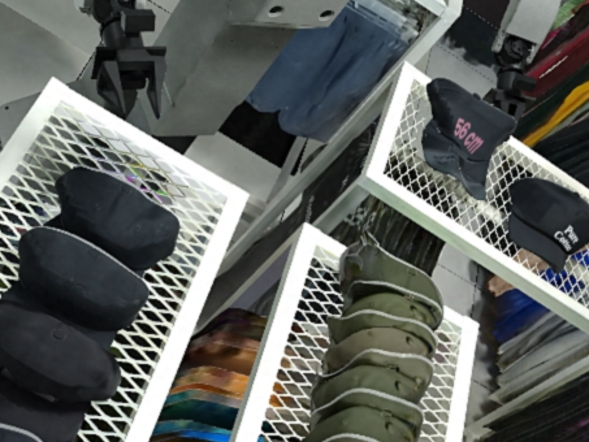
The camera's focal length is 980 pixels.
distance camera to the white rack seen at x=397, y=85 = 2.14m
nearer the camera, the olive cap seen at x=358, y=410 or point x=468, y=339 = the olive cap seen at x=358, y=410
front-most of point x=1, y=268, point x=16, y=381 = point x=16, y=381
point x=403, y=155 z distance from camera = 2.12m
